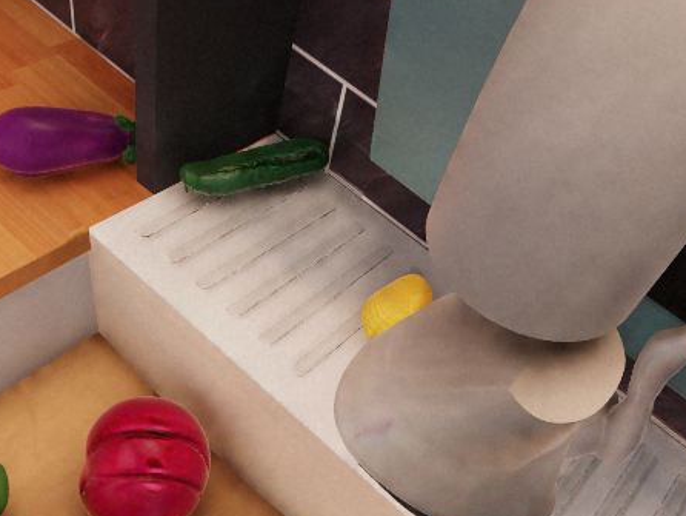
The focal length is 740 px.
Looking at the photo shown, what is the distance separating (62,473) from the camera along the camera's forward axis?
0.32 meters

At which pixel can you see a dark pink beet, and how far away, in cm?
[168,445], 28.5 cm

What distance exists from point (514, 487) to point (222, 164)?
254 mm

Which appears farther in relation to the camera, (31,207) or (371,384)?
(31,207)

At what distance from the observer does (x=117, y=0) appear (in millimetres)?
366

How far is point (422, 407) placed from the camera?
0.10 meters

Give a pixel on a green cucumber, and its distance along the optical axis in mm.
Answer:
(237, 177), 334 mm

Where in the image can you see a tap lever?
(665, 345)

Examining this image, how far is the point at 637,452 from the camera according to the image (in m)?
0.30

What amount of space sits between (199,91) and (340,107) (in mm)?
66

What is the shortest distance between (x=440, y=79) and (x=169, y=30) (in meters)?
0.10

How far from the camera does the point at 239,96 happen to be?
343mm

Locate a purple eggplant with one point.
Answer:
(31, 137)

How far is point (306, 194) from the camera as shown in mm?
360

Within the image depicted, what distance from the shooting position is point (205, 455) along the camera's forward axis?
0.988ft

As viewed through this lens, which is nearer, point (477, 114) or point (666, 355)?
point (477, 114)

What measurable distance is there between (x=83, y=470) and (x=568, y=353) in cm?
25.6

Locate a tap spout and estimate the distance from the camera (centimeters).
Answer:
(579, 176), 6.8 centimeters

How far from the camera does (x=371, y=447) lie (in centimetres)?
10.4

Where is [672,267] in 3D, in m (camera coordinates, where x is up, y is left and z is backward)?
(-0.003, -0.103, -0.230)

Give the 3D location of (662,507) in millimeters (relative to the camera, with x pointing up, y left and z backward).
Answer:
(-98, -126, -281)

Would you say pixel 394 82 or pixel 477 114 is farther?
pixel 394 82
